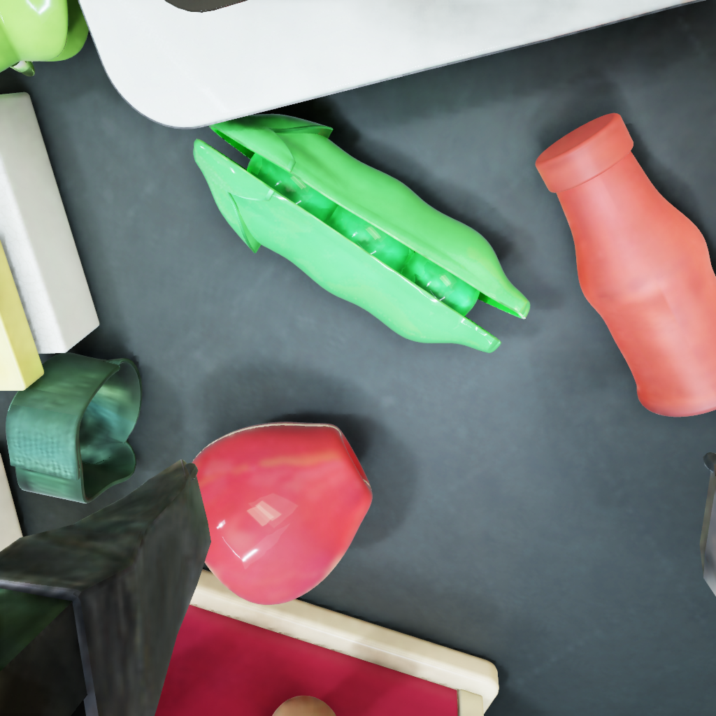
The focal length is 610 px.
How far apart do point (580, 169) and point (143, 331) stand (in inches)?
5.46

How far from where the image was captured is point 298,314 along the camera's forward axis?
188 millimetres

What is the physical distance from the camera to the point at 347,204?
14.5cm

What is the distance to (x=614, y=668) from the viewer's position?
24.1 cm

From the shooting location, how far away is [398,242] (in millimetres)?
152

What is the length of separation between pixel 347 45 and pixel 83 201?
10.0 cm

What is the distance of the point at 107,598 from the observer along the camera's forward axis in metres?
0.050

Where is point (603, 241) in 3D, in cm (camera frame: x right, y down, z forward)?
(5.8, -2.8, 14.4)

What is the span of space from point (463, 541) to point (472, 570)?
0.047 feet

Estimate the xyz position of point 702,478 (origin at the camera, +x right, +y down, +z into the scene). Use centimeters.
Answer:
(11.2, 3.9, 19.7)

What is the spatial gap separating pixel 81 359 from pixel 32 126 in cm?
7.0

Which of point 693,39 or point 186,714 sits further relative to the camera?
point 186,714

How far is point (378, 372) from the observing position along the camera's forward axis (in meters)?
0.194

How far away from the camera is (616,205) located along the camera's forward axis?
139 mm

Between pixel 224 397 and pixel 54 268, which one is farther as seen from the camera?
pixel 224 397

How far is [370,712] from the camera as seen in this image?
0.221 m

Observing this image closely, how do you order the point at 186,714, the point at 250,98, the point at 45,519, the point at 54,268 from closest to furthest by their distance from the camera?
the point at 250,98, the point at 54,268, the point at 186,714, the point at 45,519
